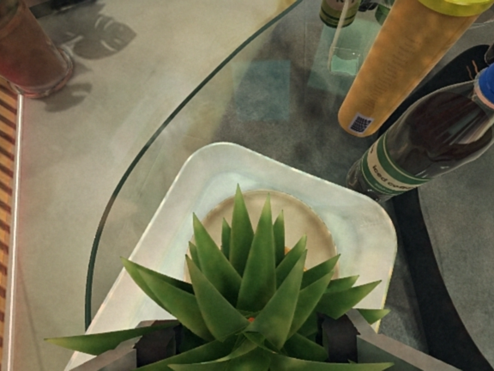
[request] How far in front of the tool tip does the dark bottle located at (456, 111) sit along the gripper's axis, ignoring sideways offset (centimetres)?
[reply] 6.1cm
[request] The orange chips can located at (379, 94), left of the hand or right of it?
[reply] Right
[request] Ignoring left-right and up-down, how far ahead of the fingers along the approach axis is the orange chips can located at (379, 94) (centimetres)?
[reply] 17.5cm
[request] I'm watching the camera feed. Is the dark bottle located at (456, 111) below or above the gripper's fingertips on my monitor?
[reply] Above
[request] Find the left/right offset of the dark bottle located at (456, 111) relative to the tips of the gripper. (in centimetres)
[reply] Right: 13.3cm
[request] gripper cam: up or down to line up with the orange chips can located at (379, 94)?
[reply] Up
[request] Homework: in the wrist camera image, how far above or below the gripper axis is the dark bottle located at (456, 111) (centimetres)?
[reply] Up: 10.5cm
